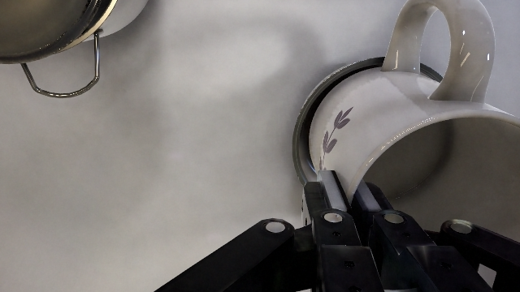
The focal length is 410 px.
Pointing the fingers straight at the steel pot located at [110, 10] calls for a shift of 9.1 centimetres left and 7.1 centimetres up.
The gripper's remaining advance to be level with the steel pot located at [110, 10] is 2.2 centimetres.
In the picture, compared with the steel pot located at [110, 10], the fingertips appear lower.
